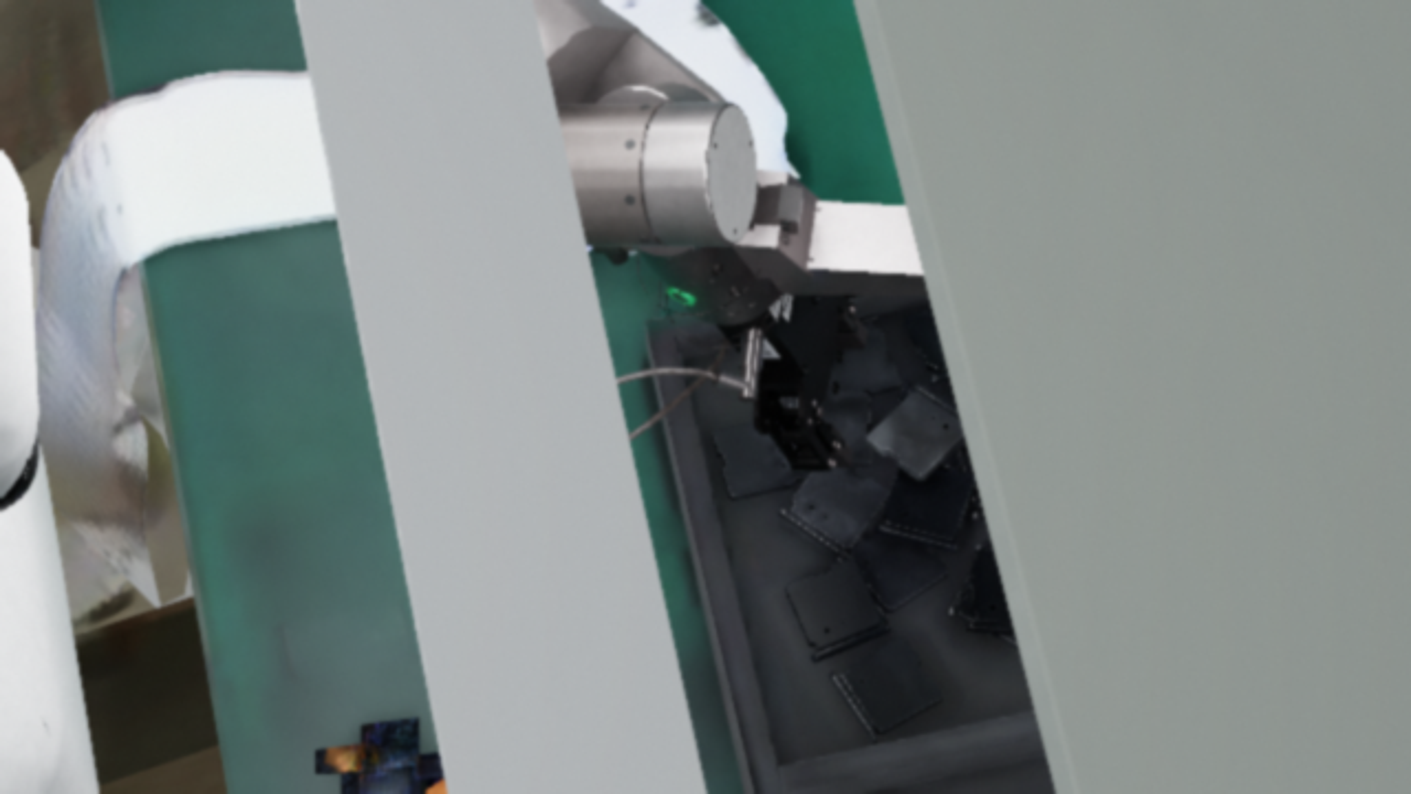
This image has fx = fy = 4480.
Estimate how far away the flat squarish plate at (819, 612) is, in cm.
224.0
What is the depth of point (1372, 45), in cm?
130.9
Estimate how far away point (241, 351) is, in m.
2.219
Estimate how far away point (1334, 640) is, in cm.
122.6
